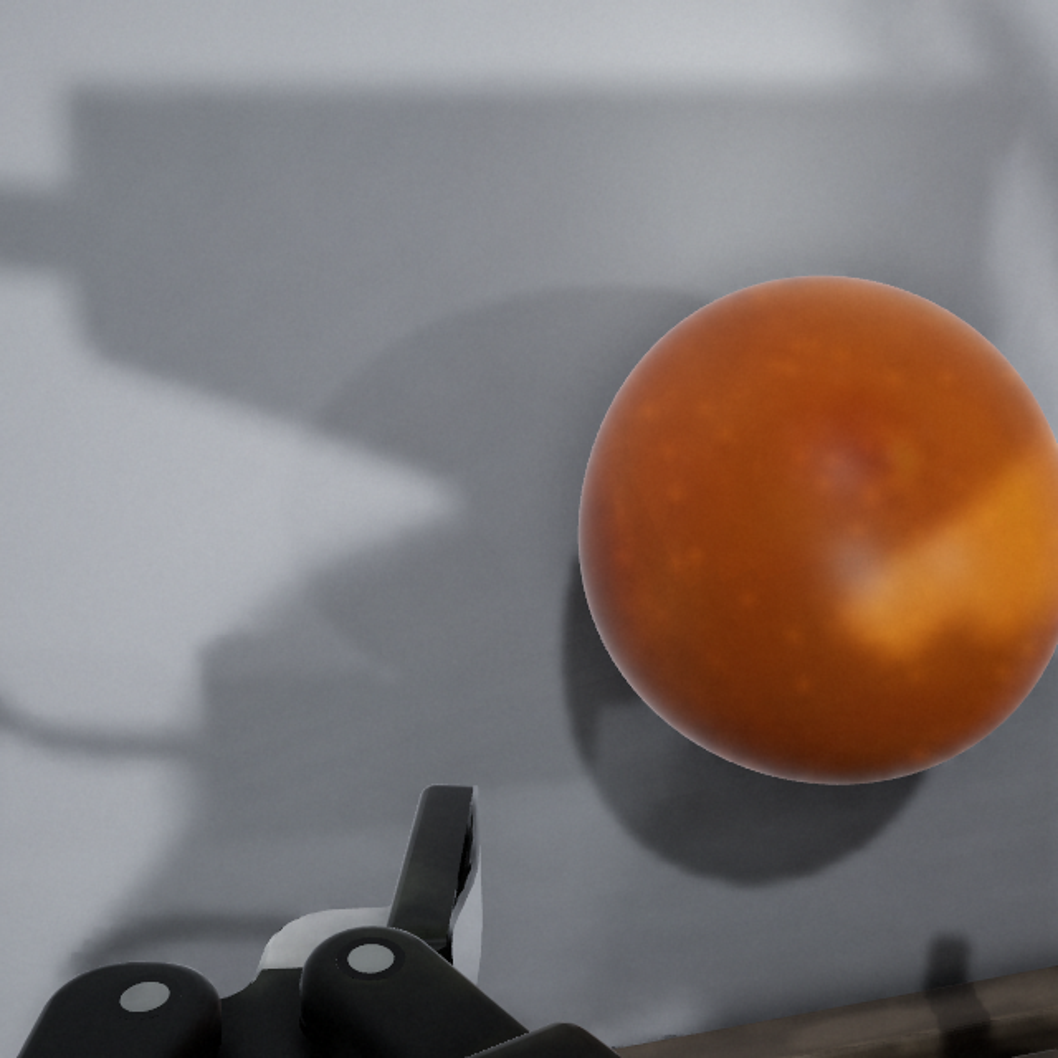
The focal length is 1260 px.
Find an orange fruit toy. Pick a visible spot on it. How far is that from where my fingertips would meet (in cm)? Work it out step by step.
Where the fingertips would meet: at (792, 817), depth: about 16.8 cm
Orange fruit toy: at (762, 500), depth: about 15.2 cm
Ahead = object depth - fingertip depth = 15.2 - 16.8 = -1.6 cm
Right of the fingertips: about -0.7 cm
Down from the fingertips: about -4.2 cm
Distance = sqrt(ahead^2 + right^2 + down^2) = sqrt((-1.6)^2 + (-0.7)^2 + (-4.2)^2) = 4.5 cm
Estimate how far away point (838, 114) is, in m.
0.20
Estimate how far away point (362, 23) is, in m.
0.20
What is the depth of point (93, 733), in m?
0.23
